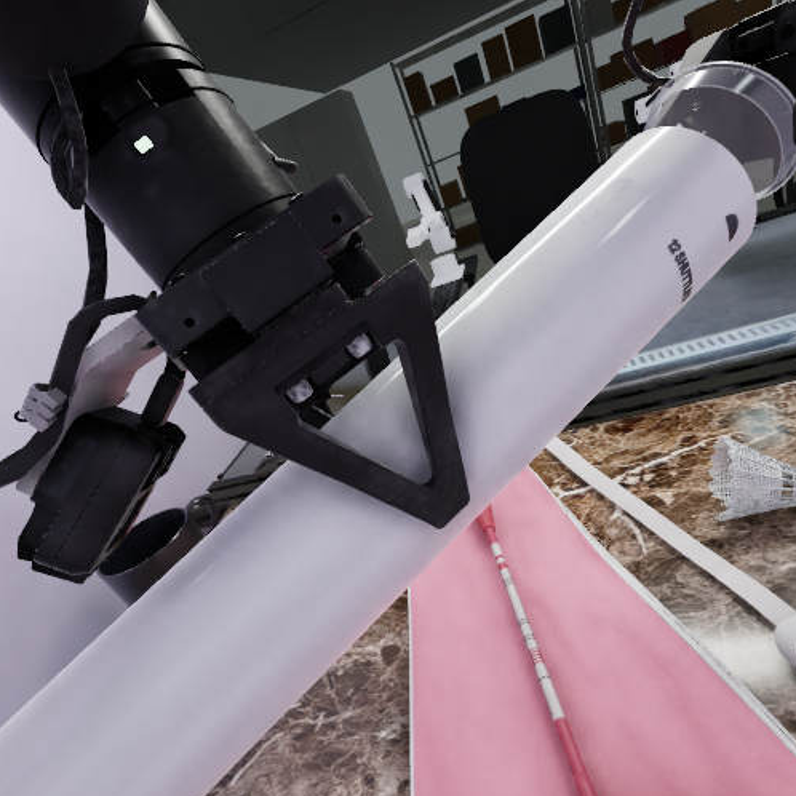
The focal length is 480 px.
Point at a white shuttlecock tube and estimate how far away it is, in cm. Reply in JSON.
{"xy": [306, 561], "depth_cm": 14.8}
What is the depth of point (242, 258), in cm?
11.8
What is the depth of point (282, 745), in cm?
33.0
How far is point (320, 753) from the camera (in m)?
0.32
